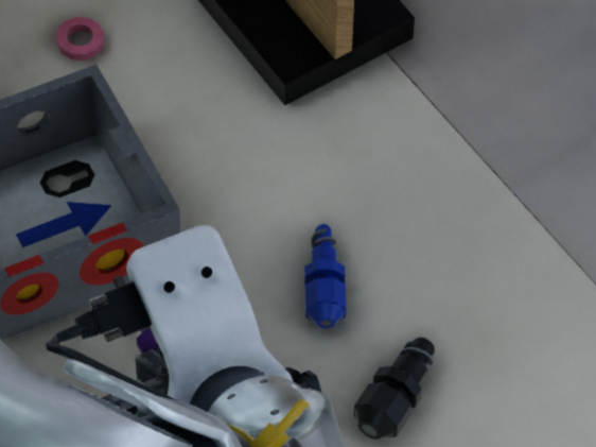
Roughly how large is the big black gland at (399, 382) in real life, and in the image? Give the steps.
Physical size ≈ 6.4 cm
Opposite edges: (366, 435), (427, 339)
Size in the image = √((427 − 366)² + (435 − 339)²) = 114 px
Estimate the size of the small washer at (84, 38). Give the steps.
Physical size ≈ 2.7 cm
Opposite edges: (56, 38), (103, 38)
Size in the image = 103 − 56 = 47 px
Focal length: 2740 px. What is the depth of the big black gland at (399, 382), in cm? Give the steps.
Distance = focal length × physical size ÷ size in the image = 2740 × 6.4 ÷ 114 = 153.8 cm
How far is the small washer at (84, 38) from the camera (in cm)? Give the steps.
Distance = focal length × physical size ÷ size in the image = 2740 × 2.7 ÷ 47 = 157.4 cm
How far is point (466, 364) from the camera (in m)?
1.492
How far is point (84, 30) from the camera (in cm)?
158.5
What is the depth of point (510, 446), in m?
1.469
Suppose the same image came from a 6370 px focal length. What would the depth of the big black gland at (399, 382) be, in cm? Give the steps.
Distance = focal length × physical size ÷ size in the image = 6370 × 6.4 ÷ 114 = 357.6 cm
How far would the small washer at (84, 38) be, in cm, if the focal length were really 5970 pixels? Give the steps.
Distance = focal length × physical size ÷ size in the image = 5970 × 2.7 ÷ 47 = 343.0 cm
